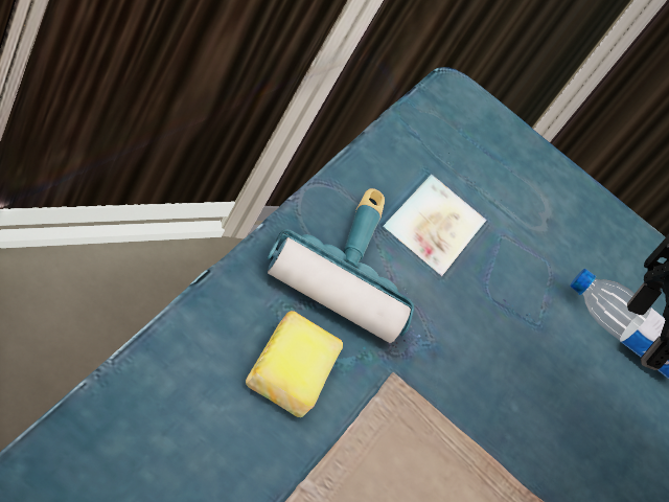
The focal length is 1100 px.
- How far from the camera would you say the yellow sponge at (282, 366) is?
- 111.2 cm
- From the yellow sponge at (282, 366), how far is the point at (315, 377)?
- 3.6 cm
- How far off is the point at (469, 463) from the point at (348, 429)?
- 14.7 cm
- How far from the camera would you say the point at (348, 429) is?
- 113.1 cm
